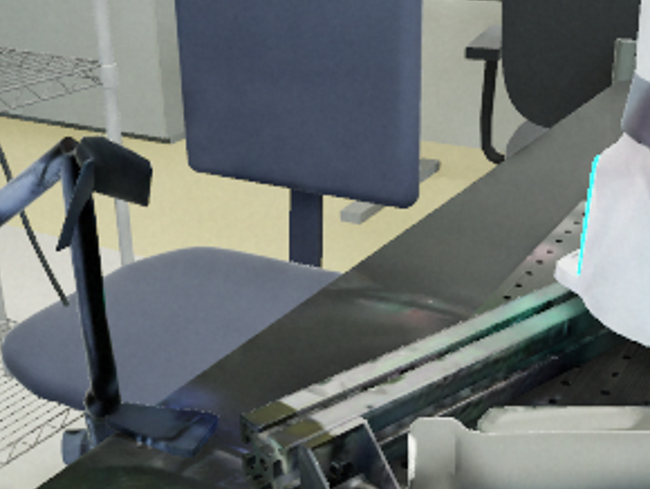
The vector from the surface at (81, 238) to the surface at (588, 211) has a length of 29 cm.
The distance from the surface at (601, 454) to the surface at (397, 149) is 101 cm.
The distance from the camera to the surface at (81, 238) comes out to 55 cm.
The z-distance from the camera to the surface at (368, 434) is 49 cm.
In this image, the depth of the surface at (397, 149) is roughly 142 cm.
